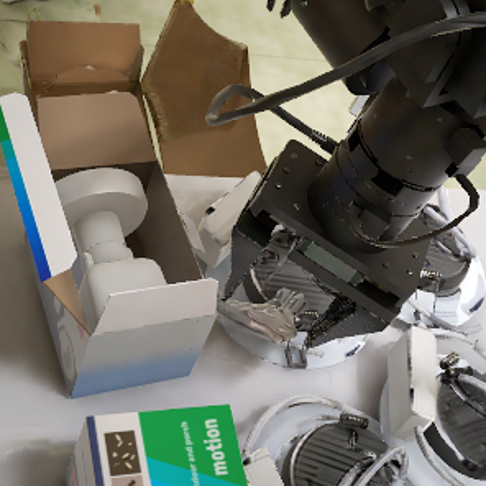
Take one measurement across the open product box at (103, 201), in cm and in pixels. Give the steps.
Actual span ≈ 18.1 cm
Edge pixels: (72, 95), (156, 382)
Apparent span = √((156 − 72)² + (382 − 95)²) = 299 px
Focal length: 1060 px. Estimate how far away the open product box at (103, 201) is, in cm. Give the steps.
Depth = focal length × actual span ÷ apparent span = 1060 × 18.1 ÷ 299 = 64.2 cm
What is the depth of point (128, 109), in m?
0.659
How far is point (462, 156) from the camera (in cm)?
52.0
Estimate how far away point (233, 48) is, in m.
1.221
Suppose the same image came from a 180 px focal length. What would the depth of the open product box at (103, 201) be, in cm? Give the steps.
Depth = focal length × actual span ÷ apparent span = 180 × 18.1 ÷ 299 = 10.9 cm
